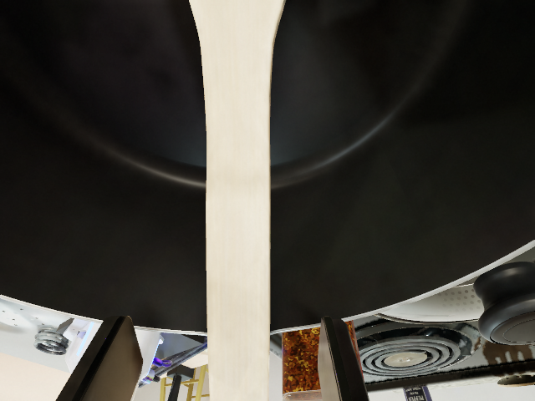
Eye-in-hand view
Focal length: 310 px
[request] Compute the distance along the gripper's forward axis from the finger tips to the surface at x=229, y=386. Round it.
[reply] 1 cm
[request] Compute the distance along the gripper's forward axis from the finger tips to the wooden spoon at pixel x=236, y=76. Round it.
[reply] 3 cm
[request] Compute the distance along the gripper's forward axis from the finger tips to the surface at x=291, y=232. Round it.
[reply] 6 cm
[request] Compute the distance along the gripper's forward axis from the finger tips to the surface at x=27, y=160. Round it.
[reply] 6 cm
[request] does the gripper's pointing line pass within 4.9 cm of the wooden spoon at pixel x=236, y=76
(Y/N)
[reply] N
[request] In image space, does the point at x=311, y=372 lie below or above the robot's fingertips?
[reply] below
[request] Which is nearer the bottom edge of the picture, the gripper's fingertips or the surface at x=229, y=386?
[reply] the surface at x=229, y=386
